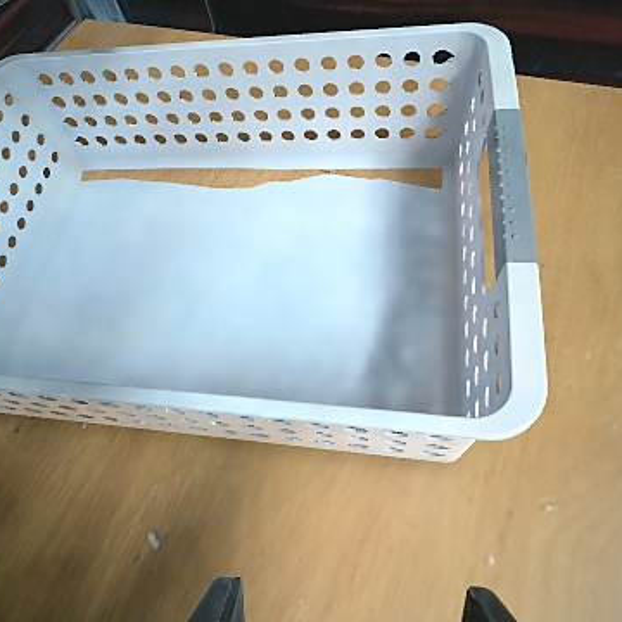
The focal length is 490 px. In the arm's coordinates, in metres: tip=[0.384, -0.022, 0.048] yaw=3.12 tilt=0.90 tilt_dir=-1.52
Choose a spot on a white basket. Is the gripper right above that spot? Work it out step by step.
White basket: pixel (190, 315)
Going straight down, the gripper lands at: (361, 598)
Error right in the picture ≈ -0.093 m
Error up in the picture ≈ 0.138 m
Picture right, in the arm's axes = (cos(yaw), sin(yaw)) = (cos(3.12), sin(3.12)) = (-1.000, 0.022)
Picture up, in the arm's axes = (-sin(yaw), cos(yaw)) = (-0.022, -1.000)
Move = error right × picture right + error up × picture up = -0.093 × (-1.000, 0.022) + 0.138 × (-0.022, -1.000) = (0.090, -0.140) m
New position = tip + move = (0.384, -0.022) + (0.090, -0.140) = (0.474, -0.162) m
Length of the move = √(0.090² + (-0.140)²) = 0.166 m
Lined up (within 0.02 m)? 0.166 ≥ 0.02, so no
